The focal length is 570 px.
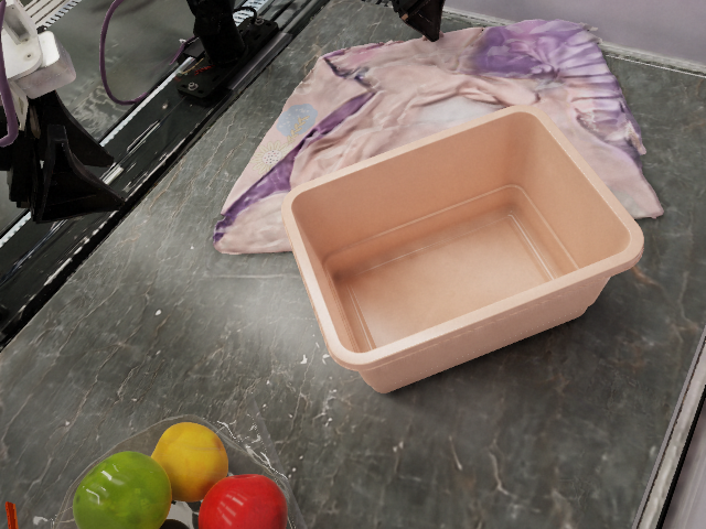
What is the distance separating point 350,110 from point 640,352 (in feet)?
1.670

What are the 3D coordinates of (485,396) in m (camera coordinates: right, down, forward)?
(0.138, 0.137, 0.594)

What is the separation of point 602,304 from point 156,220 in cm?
58.7

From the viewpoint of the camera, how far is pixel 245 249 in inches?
29.26

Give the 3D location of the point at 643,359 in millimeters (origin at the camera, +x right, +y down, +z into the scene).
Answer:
(299, 98, 588)

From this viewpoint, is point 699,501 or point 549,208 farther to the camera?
point 549,208

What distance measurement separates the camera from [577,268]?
24.02 inches

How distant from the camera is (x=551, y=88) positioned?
2.649 feet

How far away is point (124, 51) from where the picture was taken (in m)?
1.027

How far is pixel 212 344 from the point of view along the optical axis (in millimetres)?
680

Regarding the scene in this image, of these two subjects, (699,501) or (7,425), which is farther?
(7,425)

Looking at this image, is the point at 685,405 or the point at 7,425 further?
the point at 7,425

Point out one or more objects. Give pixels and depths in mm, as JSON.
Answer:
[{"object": "plastic bin", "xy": [430, 287], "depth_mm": 670}]

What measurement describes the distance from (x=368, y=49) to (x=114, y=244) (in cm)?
49.6

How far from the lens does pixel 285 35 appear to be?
977mm

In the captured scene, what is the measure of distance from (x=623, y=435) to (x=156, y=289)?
564 millimetres

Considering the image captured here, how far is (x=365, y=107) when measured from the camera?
848mm

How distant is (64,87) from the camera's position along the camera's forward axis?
997 millimetres
